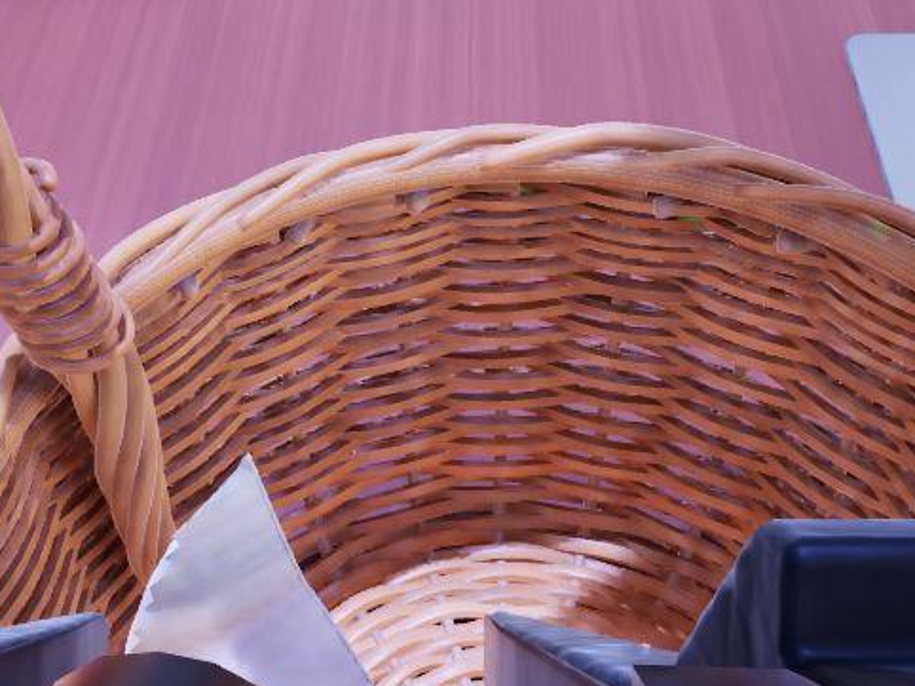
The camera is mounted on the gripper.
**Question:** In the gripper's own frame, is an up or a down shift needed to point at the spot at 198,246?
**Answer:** Up.

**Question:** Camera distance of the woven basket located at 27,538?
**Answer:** 200 millimeters.

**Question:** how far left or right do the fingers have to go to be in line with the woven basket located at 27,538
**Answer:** 45 millimeters to the left.

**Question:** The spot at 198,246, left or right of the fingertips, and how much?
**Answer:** 21 millimeters to the left.

